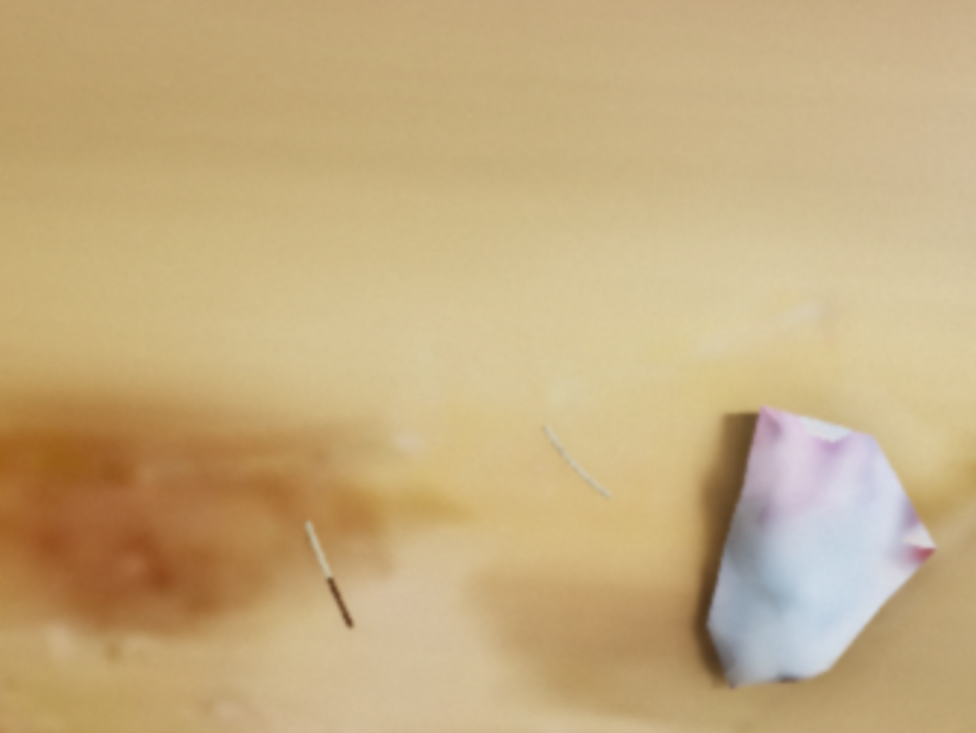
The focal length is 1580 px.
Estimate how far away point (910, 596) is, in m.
0.246
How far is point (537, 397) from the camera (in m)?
0.241
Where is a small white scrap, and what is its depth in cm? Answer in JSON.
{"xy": [789, 567], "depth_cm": 23.4}
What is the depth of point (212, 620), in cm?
25.3
